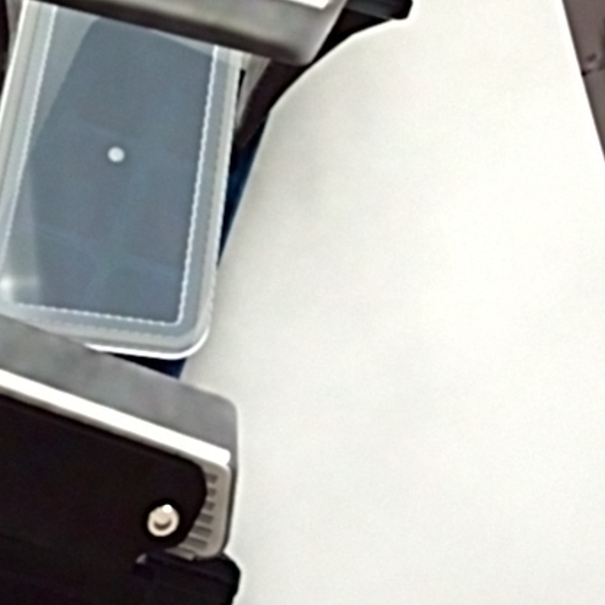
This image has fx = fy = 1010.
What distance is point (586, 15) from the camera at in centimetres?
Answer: about 90.9 cm
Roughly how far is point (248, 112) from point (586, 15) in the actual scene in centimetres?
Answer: about 69.3 cm
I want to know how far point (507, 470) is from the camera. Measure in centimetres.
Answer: about 36.8 cm
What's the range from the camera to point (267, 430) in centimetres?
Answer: about 34.5 cm
